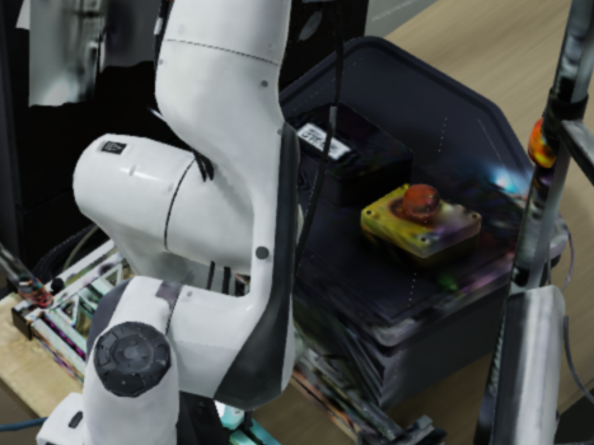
The width of the emergency stop box is 13 centimeters.
Measured from the camera, the emergency stop box is 195 centimeters away.
